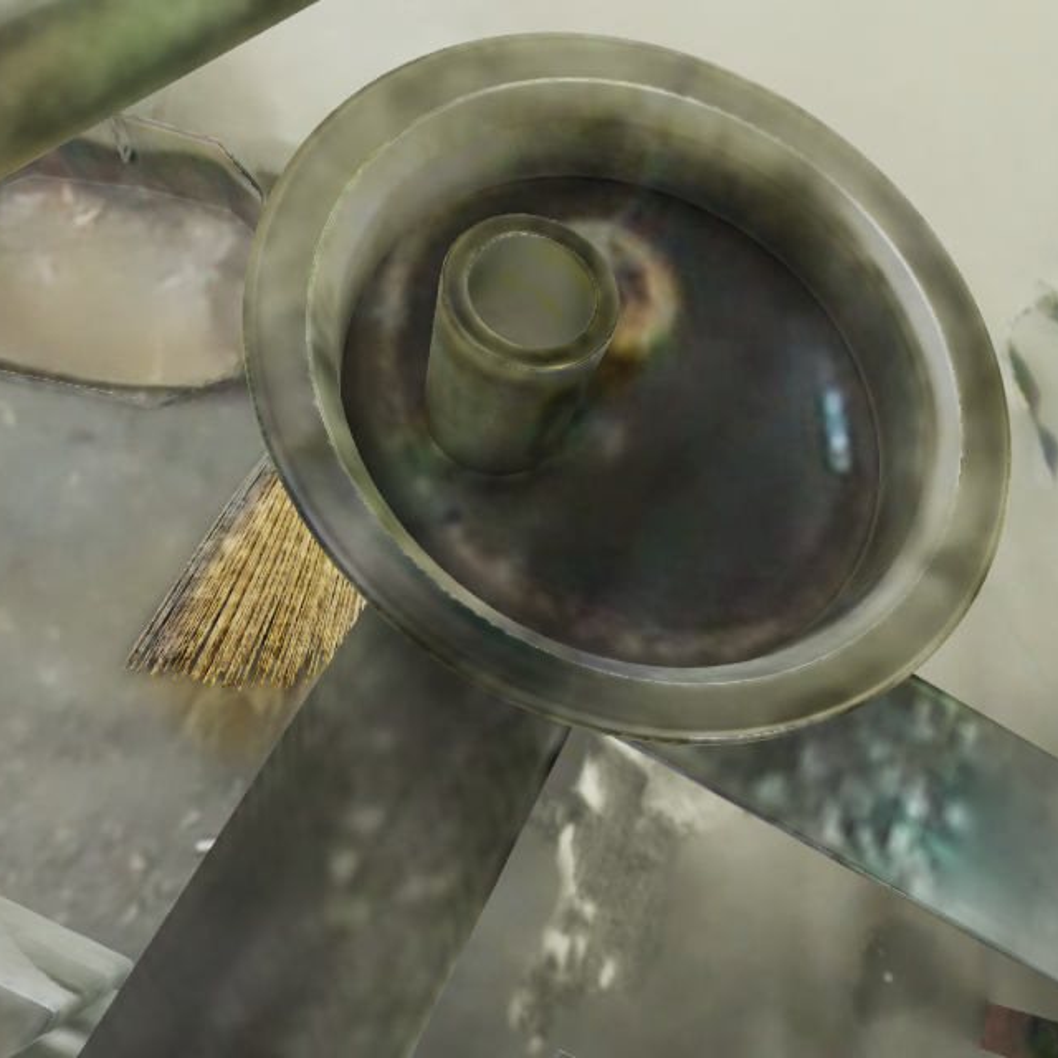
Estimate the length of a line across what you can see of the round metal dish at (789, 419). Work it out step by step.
True size: about 13.4 cm
Edges: (341, 104), (911, 674)
Apparent size = sqrt((911 - 341)^2 + (674 - 104)^2) = 806 px
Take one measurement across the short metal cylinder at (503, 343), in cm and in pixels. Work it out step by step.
True size: about 2.6 cm
Edges: (433, 333), (601, 357)
Apparent size = sqrt((601 - 433)^2 + (357 - 333)^2) = 170 px
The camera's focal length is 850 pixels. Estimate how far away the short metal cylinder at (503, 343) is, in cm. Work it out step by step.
Distance = focal length * true size / apparent size = 850 * 2.6 / 170 = 13.0 cm
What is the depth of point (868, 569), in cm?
16.4
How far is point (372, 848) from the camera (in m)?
0.166
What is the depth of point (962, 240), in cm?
126.3
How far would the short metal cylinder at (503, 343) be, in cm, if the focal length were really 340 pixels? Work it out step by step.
Distance = focal length * true size / apparent size = 340 * 2.6 / 170 = 5.2 cm
